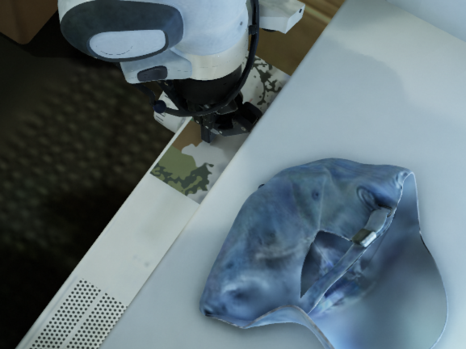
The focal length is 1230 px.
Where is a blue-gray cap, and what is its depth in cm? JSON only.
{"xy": [300, 252], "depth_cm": 114.8}
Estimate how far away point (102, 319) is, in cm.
131.4
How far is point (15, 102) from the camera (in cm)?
211.4
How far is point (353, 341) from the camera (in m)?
1.124
